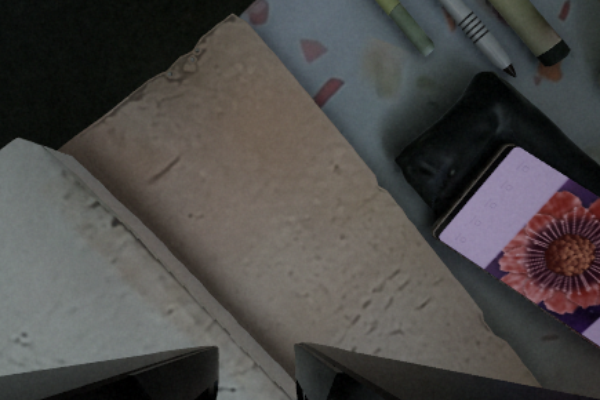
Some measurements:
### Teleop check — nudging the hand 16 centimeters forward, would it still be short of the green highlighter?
no

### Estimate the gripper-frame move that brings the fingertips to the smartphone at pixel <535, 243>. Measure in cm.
16.2 right, 3.1 up, 8.7 forward

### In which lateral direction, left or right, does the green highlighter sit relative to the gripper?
right

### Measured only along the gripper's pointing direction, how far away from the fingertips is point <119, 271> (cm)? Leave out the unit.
4.7

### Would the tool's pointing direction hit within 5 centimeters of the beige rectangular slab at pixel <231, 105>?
no

